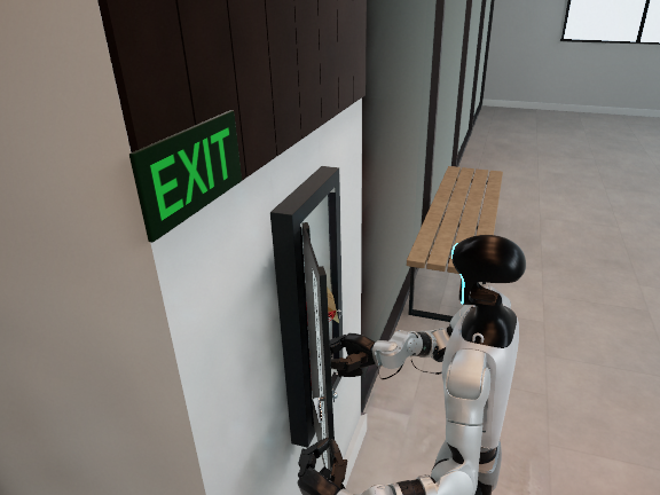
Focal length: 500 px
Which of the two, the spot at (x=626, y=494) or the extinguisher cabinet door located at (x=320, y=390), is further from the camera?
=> The spot at (x=626, y=494)
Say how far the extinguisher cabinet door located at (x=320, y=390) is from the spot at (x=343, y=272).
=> 53.6 centimetres
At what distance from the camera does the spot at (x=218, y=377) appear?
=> 91.4 centimetres
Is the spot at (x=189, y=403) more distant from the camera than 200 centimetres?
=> No
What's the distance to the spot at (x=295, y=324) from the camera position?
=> 113.7 centimetres
